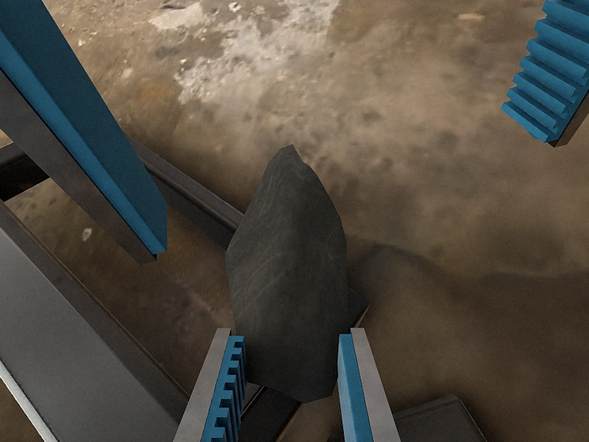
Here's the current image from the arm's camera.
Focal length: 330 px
Query: Could you estimate how far the surface at (154, 425) is from the camera? In centimetres, please. Roughly is fine.
Result: 12
Query: Guess how far the surface at (341, 239) is from the lens. In centimetres, please. Roughly is fine.
Result: 11
Query: What's the camera depth reading for the surface at (116, 399)? In centimetres, please. Roughly is fine.
Result: 13
Query: Find the depth of the surface at (152, 231). In centimetres, please. Roughly is fine.
Result: 7
Query: I want the one farther from the camera, the surface at (357, 311) or the surface at (18, 171).
Result: surface at (18, 171)
Query: Please tell me the depth of the surface at (259, 412) as seen from the camera. In centimetres, please. Roughly is fine.
Result: 12
